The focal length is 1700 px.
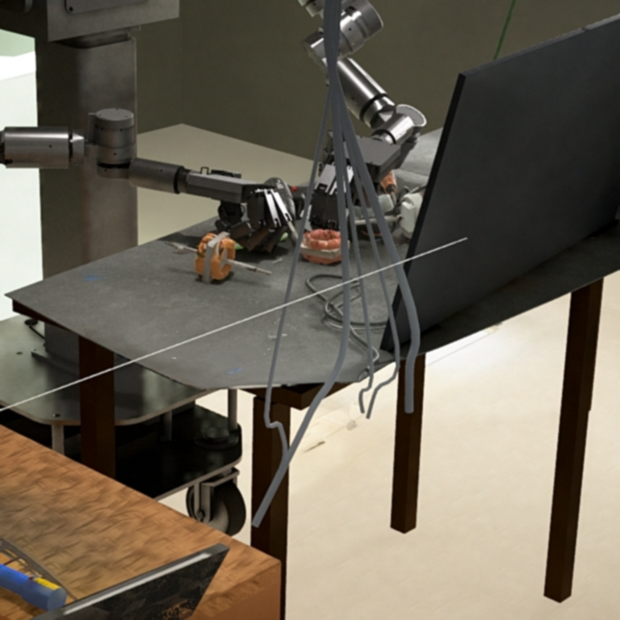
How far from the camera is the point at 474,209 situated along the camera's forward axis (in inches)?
100.23

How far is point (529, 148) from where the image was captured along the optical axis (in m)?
2.616

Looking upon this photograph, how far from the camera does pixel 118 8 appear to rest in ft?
10.009

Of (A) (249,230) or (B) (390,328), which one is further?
(A) (249,230)

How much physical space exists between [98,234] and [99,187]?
3.56 inches

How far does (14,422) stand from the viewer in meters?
3.212

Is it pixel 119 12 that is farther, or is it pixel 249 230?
pixel 119 12

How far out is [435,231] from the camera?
2.463 m

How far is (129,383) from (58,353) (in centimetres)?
17.1

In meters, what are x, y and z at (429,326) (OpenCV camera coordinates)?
(0.184, 0.025, 2.618)

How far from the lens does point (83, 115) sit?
3.083 m

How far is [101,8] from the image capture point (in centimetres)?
301.6

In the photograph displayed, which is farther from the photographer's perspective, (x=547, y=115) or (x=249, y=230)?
(x=249, y=230)

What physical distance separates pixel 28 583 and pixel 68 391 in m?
1.070

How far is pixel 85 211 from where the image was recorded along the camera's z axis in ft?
10.333

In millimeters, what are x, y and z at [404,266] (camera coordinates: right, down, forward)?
(136, -62, 2454)

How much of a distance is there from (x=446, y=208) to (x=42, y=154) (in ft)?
2.641

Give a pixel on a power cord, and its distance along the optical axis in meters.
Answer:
(323,298), 2.710 meters
